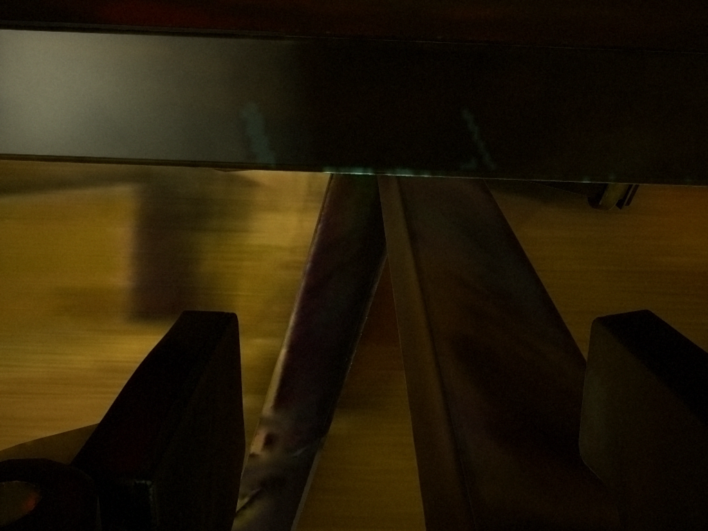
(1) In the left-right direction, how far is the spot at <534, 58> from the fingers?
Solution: 2.0 centimeters right
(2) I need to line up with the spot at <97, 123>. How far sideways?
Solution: 5.0 centimeters left
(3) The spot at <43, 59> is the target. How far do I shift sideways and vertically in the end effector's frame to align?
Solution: 5.6 centimeters left, then 4.2 centimeters up
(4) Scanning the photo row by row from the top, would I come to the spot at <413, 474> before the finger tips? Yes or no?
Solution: No
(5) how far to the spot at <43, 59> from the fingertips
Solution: 7.3 centimeters
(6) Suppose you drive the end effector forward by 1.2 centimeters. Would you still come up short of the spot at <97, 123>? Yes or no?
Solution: Yes
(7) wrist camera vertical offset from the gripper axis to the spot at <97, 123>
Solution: 3.2 centimeters up
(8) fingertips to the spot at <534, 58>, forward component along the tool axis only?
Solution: 2.3 centimeters
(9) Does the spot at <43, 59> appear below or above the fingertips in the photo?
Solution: Above
